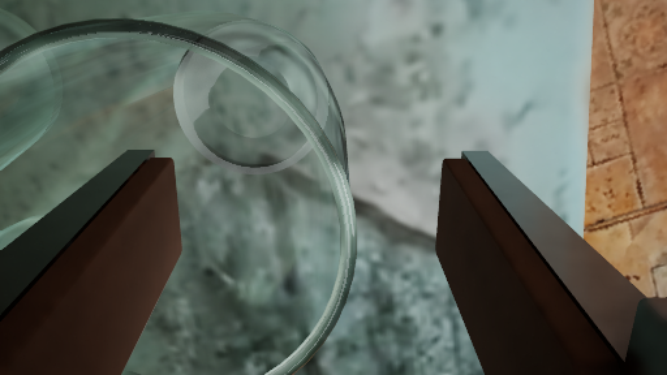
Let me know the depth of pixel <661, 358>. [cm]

3.4 cm.

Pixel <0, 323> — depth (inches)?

1.7 in.

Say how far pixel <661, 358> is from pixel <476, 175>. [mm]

42 mm.

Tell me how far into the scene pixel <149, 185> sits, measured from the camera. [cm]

6.9 cm.

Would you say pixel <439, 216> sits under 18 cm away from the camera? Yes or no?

Yes.

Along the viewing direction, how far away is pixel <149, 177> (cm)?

7.2 cm.

